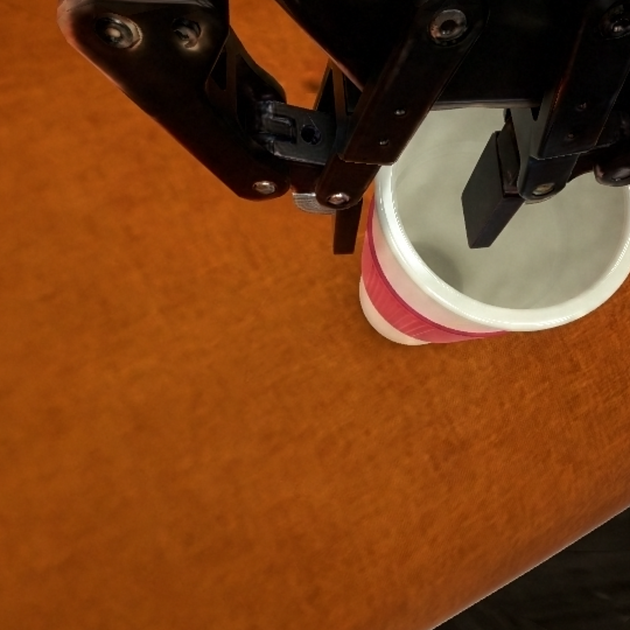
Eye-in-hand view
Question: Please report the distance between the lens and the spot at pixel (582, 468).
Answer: 31.9 cm.

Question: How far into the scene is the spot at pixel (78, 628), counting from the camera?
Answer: 27.5 cm.

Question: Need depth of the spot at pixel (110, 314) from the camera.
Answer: 29.4 cm.

